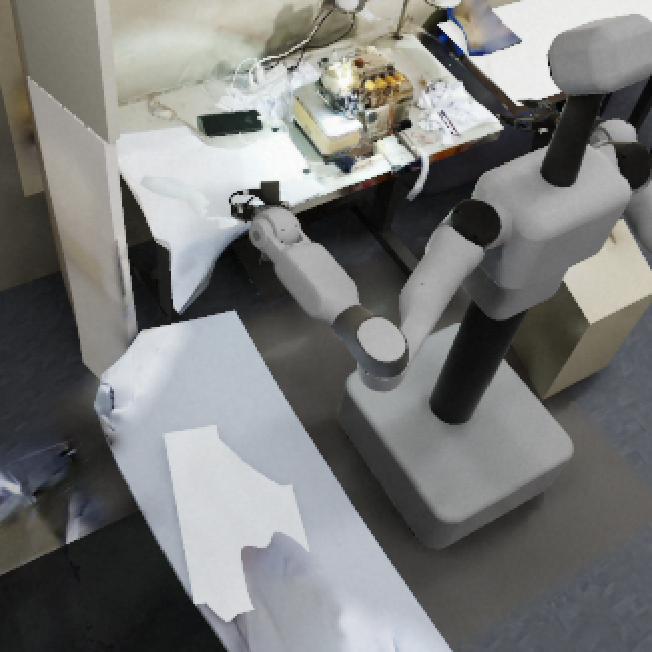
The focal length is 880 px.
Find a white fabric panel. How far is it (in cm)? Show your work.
Location: (211, 472)
Endpoints: (180, 530), (298, 508)
Span in the image = sqrt((298 - 180)^2 + (530 - 508)^2) = 120 px
Physical span: about 26.1 cm
Depth = focal length * physical span / span in the image = 880 * 26.1 / 120 = 191.4 cm
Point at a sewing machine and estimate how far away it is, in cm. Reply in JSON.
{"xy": [368, 79], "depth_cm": 235.4}
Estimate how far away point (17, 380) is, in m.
2.770
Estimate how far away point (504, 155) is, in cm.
330.9
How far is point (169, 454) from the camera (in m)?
1.993
